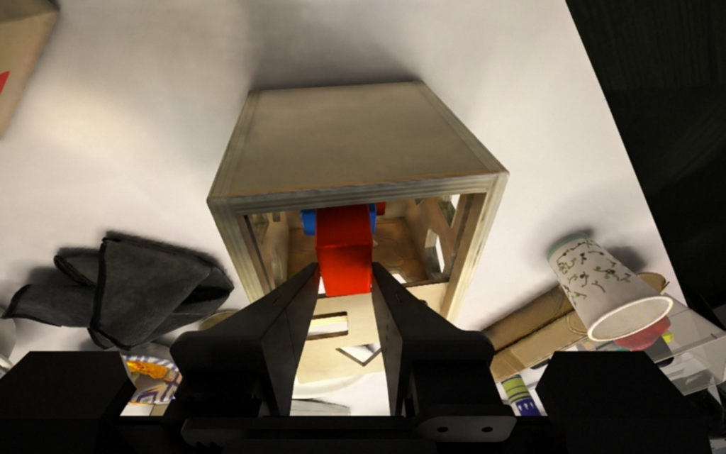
Which one is more distant from the lens: the surface at (597, 221) or the surface at (43, 261)?
=> Farther: the surface at (597, 221)
How much greater is the camera distance to the patterned paper cup at (624, 303) than to the surface at (271, 394) (inches)?
=> 8.4 inches.
Where along the depth axis is the black cloth at (127, 287), counting from the camera (inches)?
=> Looks like 12.4 inches.
What's the range from the camera to the surface at (642, 320) (inches)?
=> Close to 14.4 inches.
Along the viewing direction, how far away is the surface at (164, 1) (inches)?
=> Maybe 7.6 inches.
